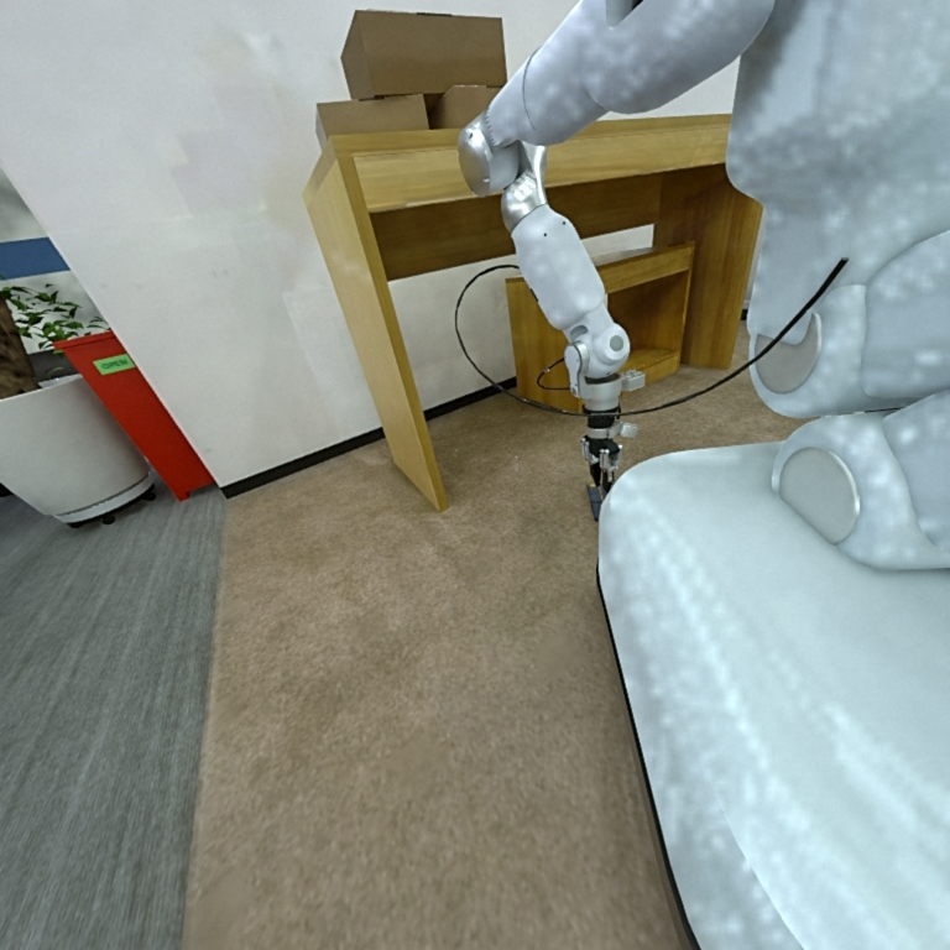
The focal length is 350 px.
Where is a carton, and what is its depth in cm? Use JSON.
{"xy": [431, 57], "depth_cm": 62.2}
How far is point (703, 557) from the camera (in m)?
0.35
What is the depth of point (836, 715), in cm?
22.5
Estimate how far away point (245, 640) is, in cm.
71.8
